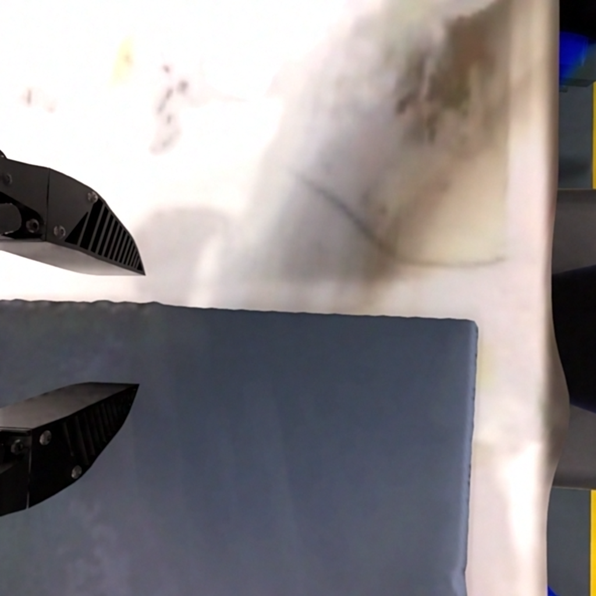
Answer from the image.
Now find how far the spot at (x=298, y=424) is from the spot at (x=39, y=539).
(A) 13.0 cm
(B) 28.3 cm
(A)
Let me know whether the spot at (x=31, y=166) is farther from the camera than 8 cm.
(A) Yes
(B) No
(A)
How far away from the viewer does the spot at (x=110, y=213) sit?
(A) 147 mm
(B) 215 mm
(A)
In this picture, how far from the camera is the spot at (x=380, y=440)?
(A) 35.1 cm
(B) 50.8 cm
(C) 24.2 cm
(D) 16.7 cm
(D)
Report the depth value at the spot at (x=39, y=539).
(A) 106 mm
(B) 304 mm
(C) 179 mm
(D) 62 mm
(C)
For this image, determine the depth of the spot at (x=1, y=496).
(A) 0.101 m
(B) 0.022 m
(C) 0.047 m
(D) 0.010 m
(A)
